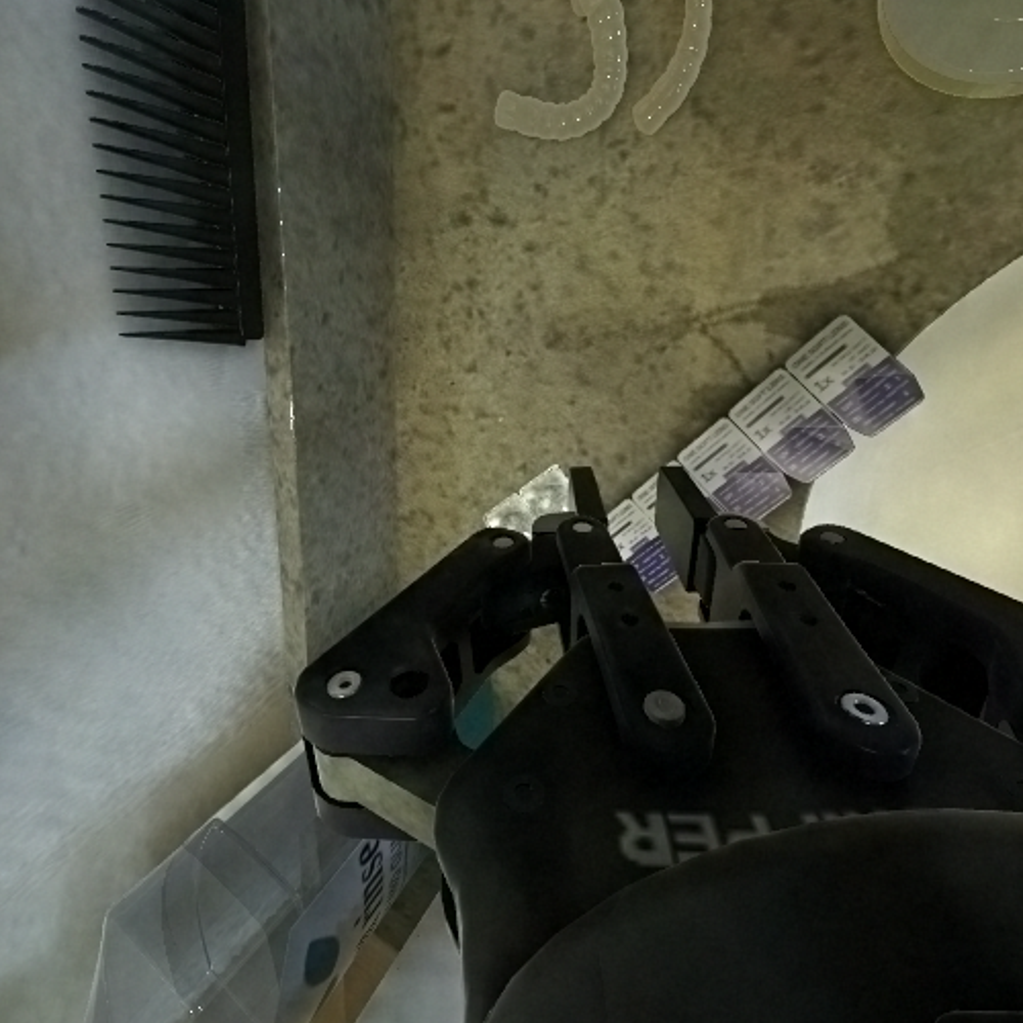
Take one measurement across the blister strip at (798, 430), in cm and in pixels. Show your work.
Physical span ≈ 4.4 cm
Edge pixels: (759, 384), (830, 467)
Apparent span = √((830 - 759)² + (467 - 384)²) = 109 px
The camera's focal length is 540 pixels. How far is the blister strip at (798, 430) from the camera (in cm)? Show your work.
Distance = focal length · physical span / apparent span = 540 · 4.4 / 109 = 21.8 cm
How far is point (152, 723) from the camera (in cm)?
24.7
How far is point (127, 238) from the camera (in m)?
0.206
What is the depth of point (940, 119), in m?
0.189
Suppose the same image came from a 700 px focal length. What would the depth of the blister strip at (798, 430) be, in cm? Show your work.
Distance = focal length · physical span / apparent span = 700 · 4.4 / 109 = 28.3 cm
